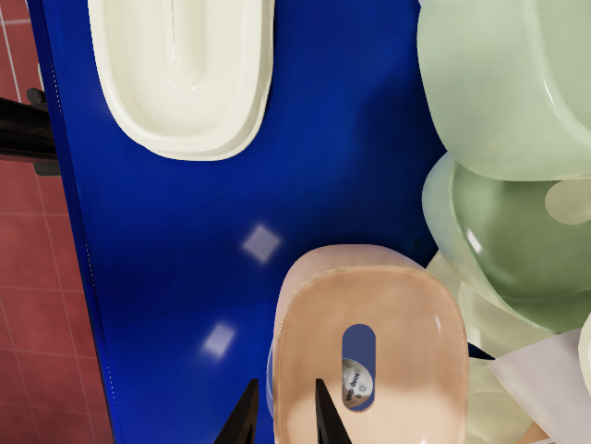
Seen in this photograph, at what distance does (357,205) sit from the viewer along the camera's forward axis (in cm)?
12.1

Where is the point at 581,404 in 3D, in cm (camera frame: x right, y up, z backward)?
(9.7, -6.2, -6.6)

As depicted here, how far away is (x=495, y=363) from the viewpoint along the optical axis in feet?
0.32

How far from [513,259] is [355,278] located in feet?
0.23

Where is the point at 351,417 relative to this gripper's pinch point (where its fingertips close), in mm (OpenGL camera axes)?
(36, -30, -15)

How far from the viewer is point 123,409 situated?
6.73 inches

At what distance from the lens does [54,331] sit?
0.93 meters

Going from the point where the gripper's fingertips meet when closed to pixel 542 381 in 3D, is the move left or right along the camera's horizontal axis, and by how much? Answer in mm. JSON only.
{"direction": "right", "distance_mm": 99}

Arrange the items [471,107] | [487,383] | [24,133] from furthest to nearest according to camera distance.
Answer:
[24,133], [487,383], [471,107]

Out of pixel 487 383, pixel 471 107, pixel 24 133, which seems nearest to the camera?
pixel 471 107

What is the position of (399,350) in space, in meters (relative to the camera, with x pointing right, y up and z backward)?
(0.058, -0.072, -0.110)

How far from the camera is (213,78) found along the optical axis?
114 millimetres

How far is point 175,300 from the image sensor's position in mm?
146

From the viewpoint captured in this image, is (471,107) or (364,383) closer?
(471,107)

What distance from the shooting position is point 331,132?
0.378 feet

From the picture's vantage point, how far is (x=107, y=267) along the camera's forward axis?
14.7 cm

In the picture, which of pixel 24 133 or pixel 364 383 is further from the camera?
pixel 24 133

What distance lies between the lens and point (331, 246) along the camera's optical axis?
119mm

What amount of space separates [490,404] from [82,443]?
74.05 inches

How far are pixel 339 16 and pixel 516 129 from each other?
0.346 ft

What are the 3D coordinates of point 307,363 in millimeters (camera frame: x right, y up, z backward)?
(7, -77, -108)

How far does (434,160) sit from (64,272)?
1349 millimetres

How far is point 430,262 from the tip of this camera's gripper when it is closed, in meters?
0.11

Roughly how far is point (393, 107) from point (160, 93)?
0.14m

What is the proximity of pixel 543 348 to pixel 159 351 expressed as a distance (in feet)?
0.74

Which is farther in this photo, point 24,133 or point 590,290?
point 24,133

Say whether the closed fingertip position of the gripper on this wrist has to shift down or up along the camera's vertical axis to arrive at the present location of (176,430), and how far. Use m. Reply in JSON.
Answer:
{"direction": "down", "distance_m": 0.097}
